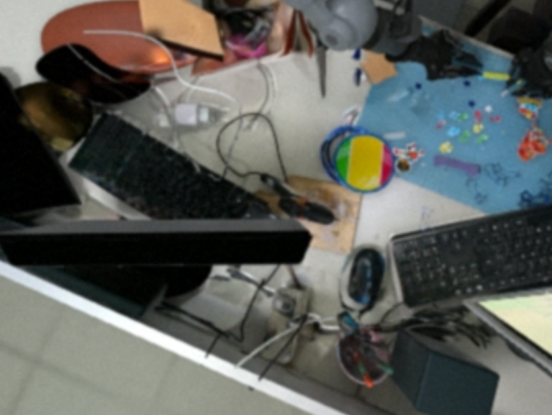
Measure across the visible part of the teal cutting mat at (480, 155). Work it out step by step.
Actual span ≈ 24.8 cm
Edges: (473, 207), (491, 80)
Span in pixels = √((491 - 473)² + (207 - 80)²) = 128 px
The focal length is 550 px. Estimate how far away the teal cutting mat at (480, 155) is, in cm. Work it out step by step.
Distance from the camera = focal length × actual span / span in pixels = 550 × 24.8 / 128 = 106.6 cm
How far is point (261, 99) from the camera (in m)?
1.041
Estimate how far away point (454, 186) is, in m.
1.021
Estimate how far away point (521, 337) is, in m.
0.730
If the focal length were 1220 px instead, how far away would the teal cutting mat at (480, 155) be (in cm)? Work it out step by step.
Distance from the camera = focal length × actual span / span in pixels = 1220 × 24.8 / 128 = 236.4 cm
